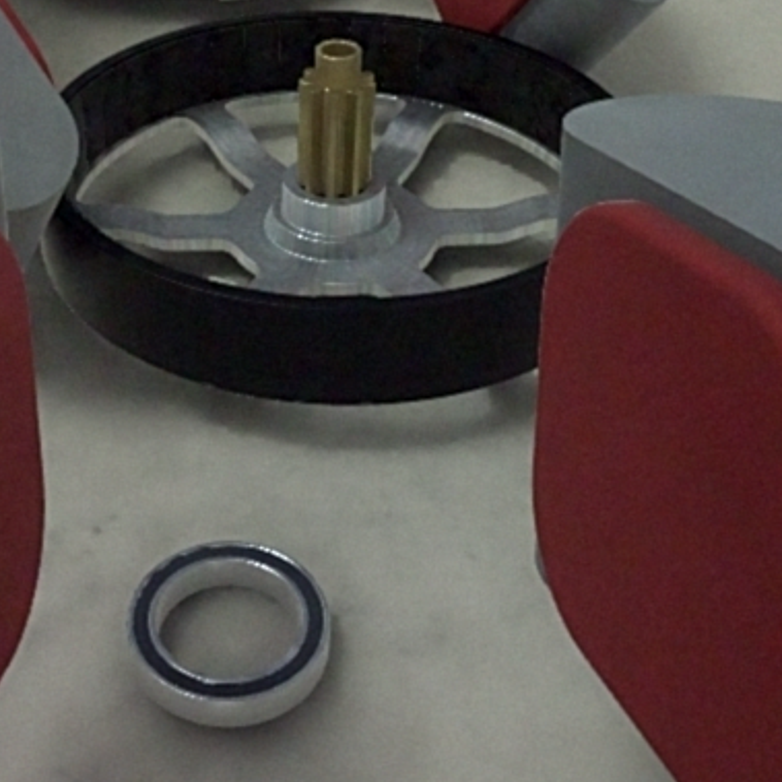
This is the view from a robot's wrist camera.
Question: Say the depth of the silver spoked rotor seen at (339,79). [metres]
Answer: Estimated at 0.174 m.

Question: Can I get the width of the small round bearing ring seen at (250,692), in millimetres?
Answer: I'd say 21 mm.

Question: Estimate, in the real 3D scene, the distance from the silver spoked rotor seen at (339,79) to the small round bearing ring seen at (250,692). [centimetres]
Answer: About 8.3 cm, straight-line.

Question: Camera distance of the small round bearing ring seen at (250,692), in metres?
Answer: 0.125 m, roughly.

